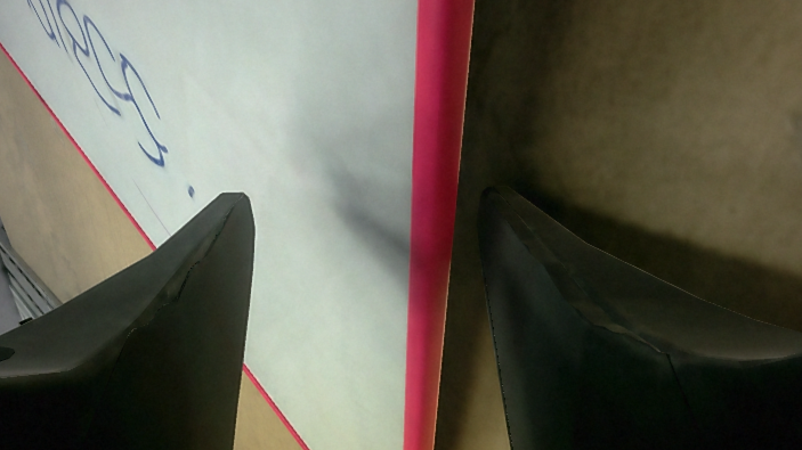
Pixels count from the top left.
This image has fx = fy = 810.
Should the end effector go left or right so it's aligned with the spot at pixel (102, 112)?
left

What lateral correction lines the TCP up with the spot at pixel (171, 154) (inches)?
left by 2.3 in

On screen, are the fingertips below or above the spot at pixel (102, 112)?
below

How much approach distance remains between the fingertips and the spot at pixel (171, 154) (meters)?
about 0.064 m

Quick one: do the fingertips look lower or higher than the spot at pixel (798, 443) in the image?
higher

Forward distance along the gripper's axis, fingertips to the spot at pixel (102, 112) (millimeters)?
about 113 mm

